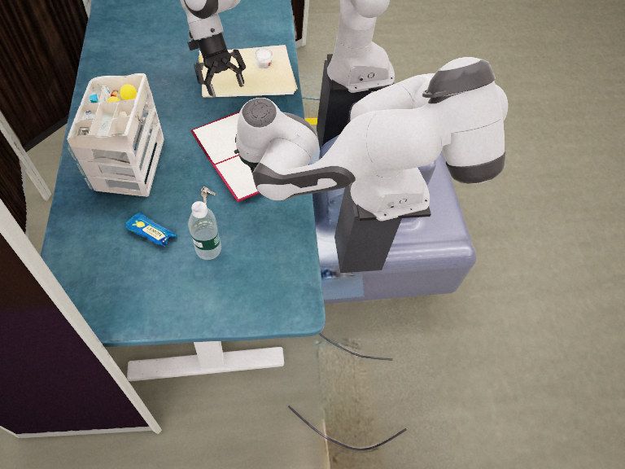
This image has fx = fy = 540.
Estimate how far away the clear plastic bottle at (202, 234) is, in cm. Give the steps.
True size ≈ 6.2 cm
Endpoints: (192, 237), (218, 231)
Size in pixels = √((218 − 192)² + (237 − 231)²) = 27 px
Depth = focal length × true size ÷ size in pixels = 540 × 6.2 ÷ 27 = 124.0 cm
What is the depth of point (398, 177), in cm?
140.2
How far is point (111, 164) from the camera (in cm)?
135.9
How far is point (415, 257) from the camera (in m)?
1.838
